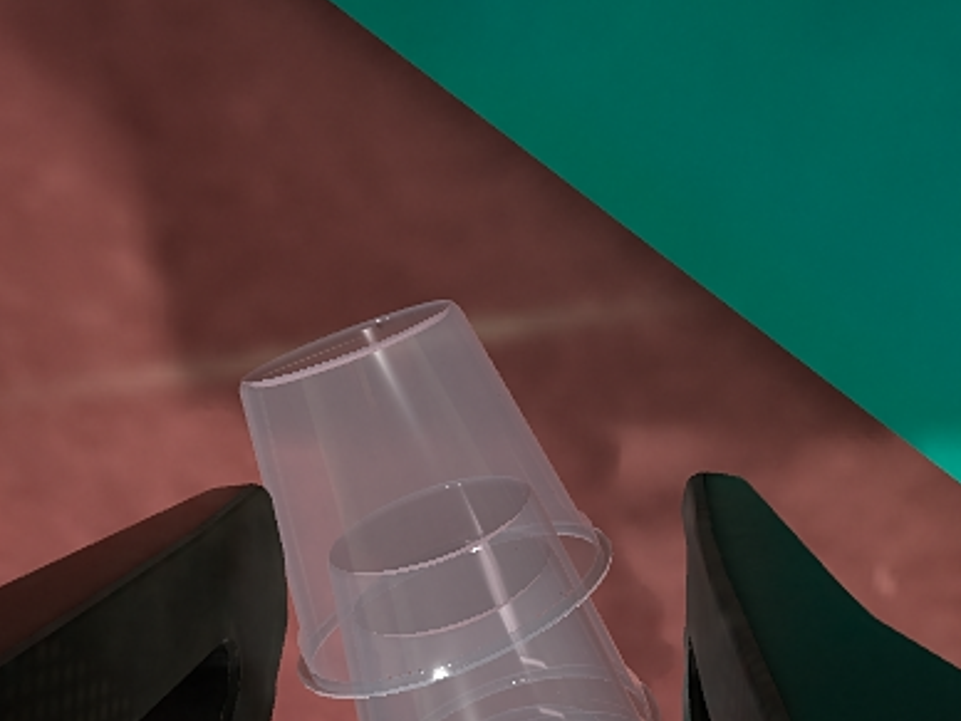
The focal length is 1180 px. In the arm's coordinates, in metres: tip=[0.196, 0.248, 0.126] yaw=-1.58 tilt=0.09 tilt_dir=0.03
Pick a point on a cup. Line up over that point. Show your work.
Cup: pixel (417, 548)
Going straight down, the gripper lands at: (527, 313)
Gap right in the picture ≈ -0.010 m
Gap up in the picture ≈ -0.014 m
Picture right, in the arm's axes = (cos(yaw), sin(yaw)) = (cos(-1.58), sin(-1.58)) = (-0.009, -1.000)
Picture up, in the arm's axes = (-sin(yaw), cos(yaw)) = (1.000, -0.009)
Move = gap right × picture right + gap up × picture up = -0.010 × (-0.009, -1.000) + (-0.014) × (1.000, -0.009) = (-0.014, 0.010) m
Target = tip + move = (0.196, 0.248) + (-0.014, 0.010) = (0.182, 0.258) m
Length of the move = √((-0.014)² + 0.010²) = 0.017 m
Lined up before the move (within 0.02 m)? 0.017 < 0.02, so yes
